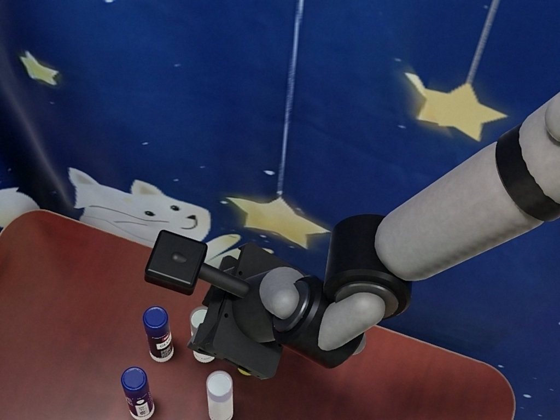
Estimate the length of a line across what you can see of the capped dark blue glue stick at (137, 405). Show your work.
Real size: about 2.5 cm
Edge pixels: (129, 408), (153, 401)
Size in the image = sqrt((153 - 129)^2 + (408 - 401)^2) = 25 px
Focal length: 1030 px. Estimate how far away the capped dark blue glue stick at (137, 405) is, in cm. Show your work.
Depth = focal length * real size / size in the image = 1030 * 2.5 / 25 = 103.0 cm
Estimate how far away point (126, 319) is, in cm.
110.8
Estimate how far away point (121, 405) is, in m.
1.063
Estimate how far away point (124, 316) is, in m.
1.110
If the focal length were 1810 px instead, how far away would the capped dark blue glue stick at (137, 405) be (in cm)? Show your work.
Depth = focal length * real size / size in the image = 1810 * 2.5 / 25 = 181.0 cm
